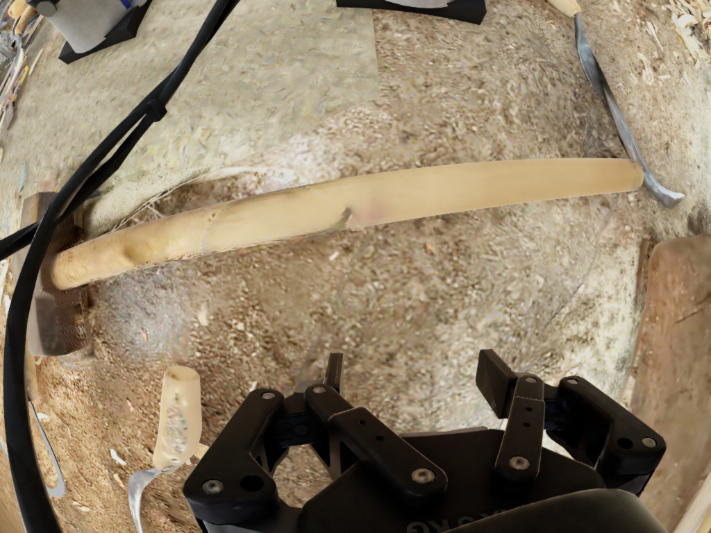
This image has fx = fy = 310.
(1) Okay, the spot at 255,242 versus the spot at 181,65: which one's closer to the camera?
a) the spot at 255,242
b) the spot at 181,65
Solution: b) the spot at 181,65
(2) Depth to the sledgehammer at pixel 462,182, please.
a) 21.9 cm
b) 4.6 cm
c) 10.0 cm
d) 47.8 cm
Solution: a) 21.9 cm
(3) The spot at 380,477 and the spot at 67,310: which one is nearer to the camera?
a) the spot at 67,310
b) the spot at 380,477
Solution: b) the spot at 380,477
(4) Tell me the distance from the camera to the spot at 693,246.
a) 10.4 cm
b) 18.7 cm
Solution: b) 18.7 cm
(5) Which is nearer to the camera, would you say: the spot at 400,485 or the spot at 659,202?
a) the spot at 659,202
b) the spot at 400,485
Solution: b) the spot at 400,485
